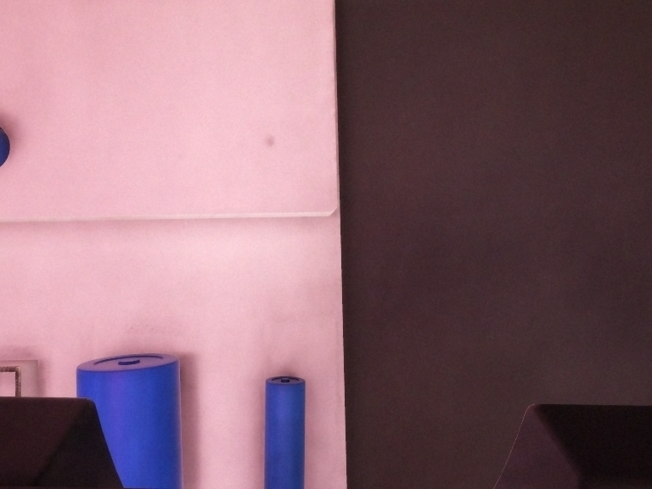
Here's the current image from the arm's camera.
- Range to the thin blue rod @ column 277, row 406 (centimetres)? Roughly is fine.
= 18
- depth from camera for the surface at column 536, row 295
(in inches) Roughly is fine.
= 8
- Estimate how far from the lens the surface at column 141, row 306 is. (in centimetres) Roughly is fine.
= 19
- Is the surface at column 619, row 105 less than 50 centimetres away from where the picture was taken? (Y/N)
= Y
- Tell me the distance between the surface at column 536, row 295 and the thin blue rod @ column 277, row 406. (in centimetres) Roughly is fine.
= 11
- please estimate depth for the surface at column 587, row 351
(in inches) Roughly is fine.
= 8
